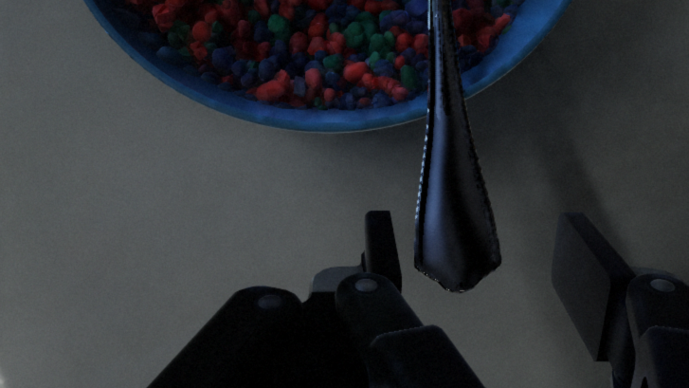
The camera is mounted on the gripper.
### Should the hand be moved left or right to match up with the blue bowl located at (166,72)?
Left.

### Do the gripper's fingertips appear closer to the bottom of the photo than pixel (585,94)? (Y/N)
Y.

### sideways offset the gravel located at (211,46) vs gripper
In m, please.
Close to 0.078 metres to the left.

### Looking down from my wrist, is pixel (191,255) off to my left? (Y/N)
Y

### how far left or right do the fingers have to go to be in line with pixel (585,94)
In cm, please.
Roughly 6.2 centimetres to the right for pixel (585,94).

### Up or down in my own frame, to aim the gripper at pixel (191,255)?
It's down.

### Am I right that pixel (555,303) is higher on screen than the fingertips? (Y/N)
N.

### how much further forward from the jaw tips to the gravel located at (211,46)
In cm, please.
I'd say 6.1 centimetres.

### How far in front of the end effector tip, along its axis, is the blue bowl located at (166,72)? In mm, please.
It's 41 millimetres.

